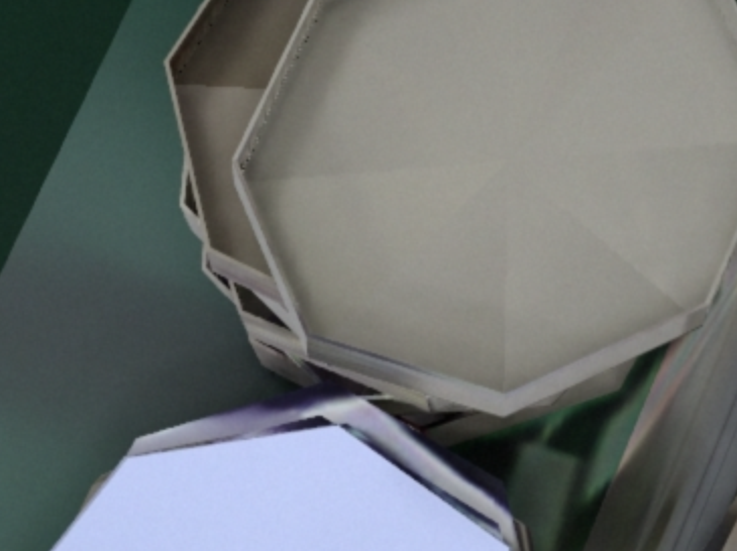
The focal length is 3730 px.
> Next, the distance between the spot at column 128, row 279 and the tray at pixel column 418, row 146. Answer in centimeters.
34
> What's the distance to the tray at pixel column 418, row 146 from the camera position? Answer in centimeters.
244
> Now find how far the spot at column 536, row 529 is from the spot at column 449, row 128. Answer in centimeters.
33
